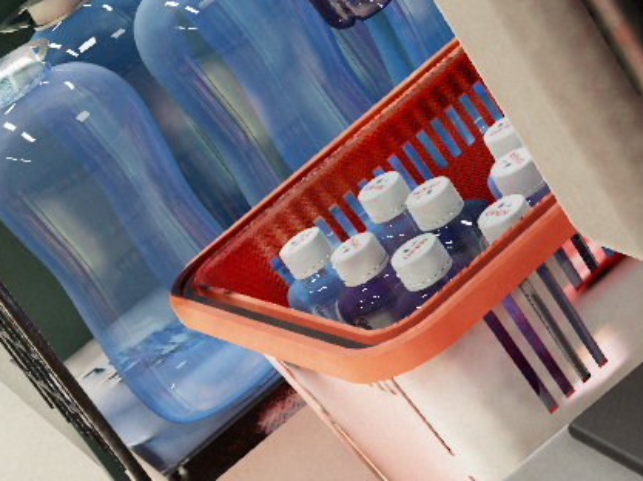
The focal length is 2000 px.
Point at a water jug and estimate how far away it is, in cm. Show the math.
Position in the image: (59, 195)
Edges: (55, 276), (184, 179)
Size in pixels = √((184 - 55)² + (276 - 179)²) = 161 px
Real size ≈ 11.3 cm
Depth = focal length · real size / size in pixels = 2000 · 11.3 / 161 = 140.4 cm
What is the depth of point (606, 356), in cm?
113.9
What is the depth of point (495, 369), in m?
1.101
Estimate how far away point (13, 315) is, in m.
1.350
